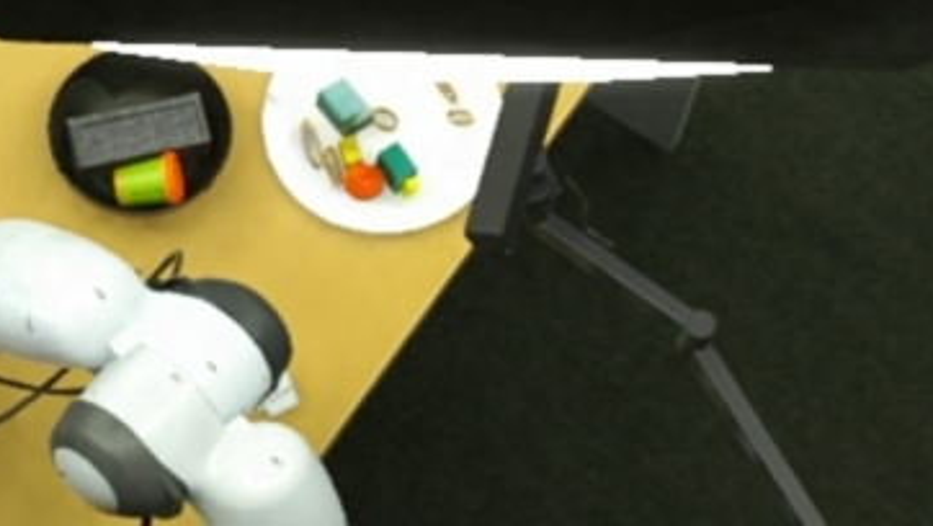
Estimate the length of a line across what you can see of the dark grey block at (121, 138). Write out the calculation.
Physical size ~ 12.8 cm
Endpoints: (70, 150), (205, 121)
Size in pixels = sqrt((205 - 70)**2 + (150 - 121)**2) = 138 px
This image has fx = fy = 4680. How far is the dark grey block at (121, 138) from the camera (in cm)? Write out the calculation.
Depth = focal length * physical size / size in pixels = 4680 * 12.8 / 138 = 434.1 cm
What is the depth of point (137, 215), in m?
4.315
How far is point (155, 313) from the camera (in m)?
3.766
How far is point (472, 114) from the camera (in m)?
4.476
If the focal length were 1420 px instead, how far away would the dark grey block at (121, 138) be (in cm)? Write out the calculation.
Depth = focal length * physical size / size in pixels = 1420 * 12.8 / 138 = 131.7 cm
